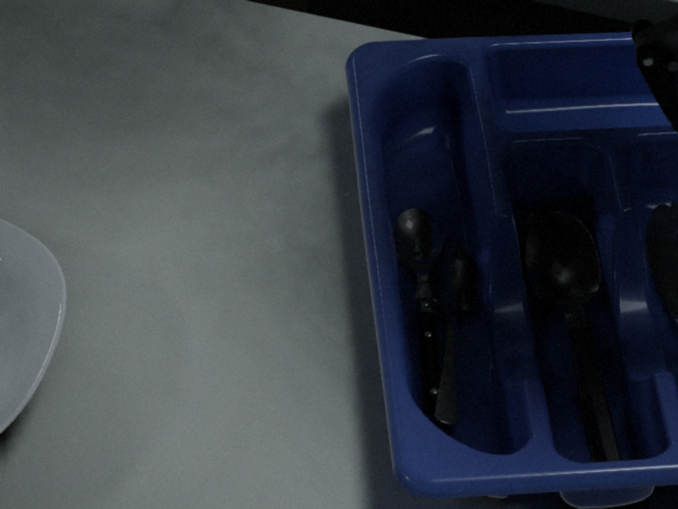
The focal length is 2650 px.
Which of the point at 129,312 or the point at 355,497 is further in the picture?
the point at 129,312

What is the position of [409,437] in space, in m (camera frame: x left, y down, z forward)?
(-0.035, 0.091, 1.318)

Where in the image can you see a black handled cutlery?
[549,243]

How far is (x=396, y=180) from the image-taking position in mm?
1523

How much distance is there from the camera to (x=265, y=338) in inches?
56.50

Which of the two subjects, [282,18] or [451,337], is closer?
[451,337]

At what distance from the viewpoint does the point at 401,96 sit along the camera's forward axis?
5.026ft

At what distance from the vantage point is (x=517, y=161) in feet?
4.871

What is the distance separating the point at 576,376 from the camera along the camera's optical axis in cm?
140.2

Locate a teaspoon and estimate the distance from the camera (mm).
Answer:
(460, 293), 1453 mm

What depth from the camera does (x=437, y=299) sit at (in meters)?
1.443

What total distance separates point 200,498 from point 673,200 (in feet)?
1.118

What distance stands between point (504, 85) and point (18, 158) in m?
0.288

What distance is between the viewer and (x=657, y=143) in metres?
1.486

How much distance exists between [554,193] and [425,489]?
0.265m

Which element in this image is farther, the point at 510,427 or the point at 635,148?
the point at 635,148

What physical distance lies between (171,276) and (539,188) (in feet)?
0.702

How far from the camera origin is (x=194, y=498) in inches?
53.24

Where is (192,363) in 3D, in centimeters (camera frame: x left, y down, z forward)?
(7.8, 5.9, 142.1)
